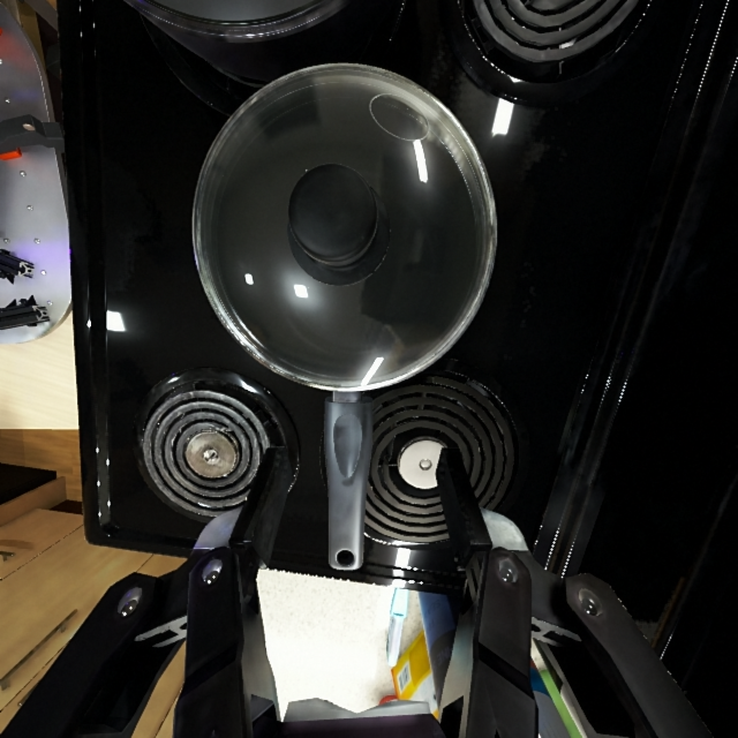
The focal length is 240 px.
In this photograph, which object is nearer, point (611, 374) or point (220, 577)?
point (220, 577)

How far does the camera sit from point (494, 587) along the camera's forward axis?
64 millimetres

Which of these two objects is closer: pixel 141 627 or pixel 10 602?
pixel 141 627

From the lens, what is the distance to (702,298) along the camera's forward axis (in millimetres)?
201

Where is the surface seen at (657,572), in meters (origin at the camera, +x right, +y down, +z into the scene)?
(0.241, 0.170, 0.203)

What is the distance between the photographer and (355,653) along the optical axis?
38.2 centimetres

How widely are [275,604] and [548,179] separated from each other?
633mm

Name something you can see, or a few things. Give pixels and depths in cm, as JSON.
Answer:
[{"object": "drawer", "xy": [51, 529], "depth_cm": 110.9}, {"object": "glass lid", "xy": [347, 290], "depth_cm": 14.1}, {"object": "pan", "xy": [319, 49], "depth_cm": 16.7}, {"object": "pot", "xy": [348, 491], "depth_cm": 18.3}]

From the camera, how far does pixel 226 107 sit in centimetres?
21.8

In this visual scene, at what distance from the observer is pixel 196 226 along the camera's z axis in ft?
0.501

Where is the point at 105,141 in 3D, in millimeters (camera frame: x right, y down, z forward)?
(-246, -213, 227)

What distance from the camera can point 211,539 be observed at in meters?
0.078

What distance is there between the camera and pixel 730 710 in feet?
0.495

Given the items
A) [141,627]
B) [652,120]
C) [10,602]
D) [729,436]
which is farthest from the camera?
[10,602]

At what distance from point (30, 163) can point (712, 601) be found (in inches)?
32.78

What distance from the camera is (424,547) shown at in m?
0.289

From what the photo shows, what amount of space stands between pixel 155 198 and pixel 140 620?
32.3 cm

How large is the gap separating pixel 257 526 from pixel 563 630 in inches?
3.53
